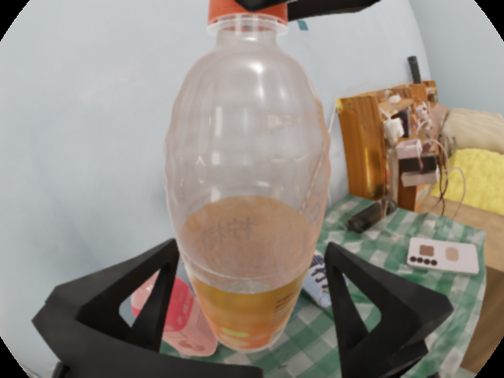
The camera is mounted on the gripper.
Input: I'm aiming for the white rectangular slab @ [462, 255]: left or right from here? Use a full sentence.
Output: To center on the white rectangular slab, the arm must translate right.
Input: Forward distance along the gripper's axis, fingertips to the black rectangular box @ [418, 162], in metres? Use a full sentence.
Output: The approach depth from the fingertips to the black rectangular box @ [418, 162] is about 0.251 m.
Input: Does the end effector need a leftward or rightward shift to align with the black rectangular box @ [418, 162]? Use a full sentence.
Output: Compared with the jaws, the black rectangular box @ [418, 162] is off to the right.
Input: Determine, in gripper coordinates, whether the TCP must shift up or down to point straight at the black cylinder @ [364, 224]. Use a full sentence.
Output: In gripper coordinates, pointing straight at the black cylinder @ [364, 224] requires the gripper to move down.
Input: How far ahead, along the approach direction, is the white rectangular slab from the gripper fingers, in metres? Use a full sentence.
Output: For the fingertips to be even with the white rectangular slab, the arm must advance 0.061 m.
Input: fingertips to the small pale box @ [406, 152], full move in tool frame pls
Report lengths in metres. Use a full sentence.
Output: Your fingertips get to the small pale box @ [406, 152] if you move the hand 0.345 m to the right, 0.003 m up and 0.279 m forward.
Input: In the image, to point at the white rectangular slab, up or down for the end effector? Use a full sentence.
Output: To aim directly at the white rectangular slab, the end effector must shift, in its own camera frame, down.
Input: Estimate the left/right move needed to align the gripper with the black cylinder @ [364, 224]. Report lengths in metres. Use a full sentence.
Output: The arm's lateral step to align the jaws with the black cylinder @ [364, 224] is 0.242 m to the right.
